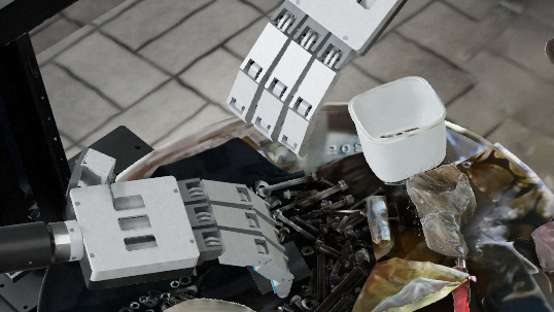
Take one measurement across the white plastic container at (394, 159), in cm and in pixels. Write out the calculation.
Actual span ≈ 10.6 cm
Edge pixels: (360, 143), (445, 113)
Span in pixels = √((445 - 360)² + (143 - 113)²) = 90 px
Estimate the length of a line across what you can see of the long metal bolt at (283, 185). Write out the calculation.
Actual span ≈ 7.1 cm
Edge pixels: (255, 190), (314, 180)
Span in pixels = √((314 - 255)² + (190 - 180)²) = 60 px
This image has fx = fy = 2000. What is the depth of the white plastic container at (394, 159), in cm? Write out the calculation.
Distance = focal length × actual span / span in pixels = 2000 × 10.6 / 90 = 235.6 cm
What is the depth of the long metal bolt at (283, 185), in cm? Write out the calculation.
Distance = focal length × actual span / span in pixels = 2000 × 7.1 / 60 = 236.7 cm
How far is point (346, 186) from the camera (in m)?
2.26
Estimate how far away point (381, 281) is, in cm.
214.9
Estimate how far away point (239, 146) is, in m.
2.33
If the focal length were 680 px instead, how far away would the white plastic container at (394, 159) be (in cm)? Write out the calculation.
Distance = focal length × actual span / span in pixels = 680 × 10.6 / 90 = 80.1 cm
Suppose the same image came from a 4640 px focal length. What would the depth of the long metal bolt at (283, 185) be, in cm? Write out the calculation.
Distance = focal length × actual span / span in pixels = 4640 × 7.1 / 60 = 549.1 cm
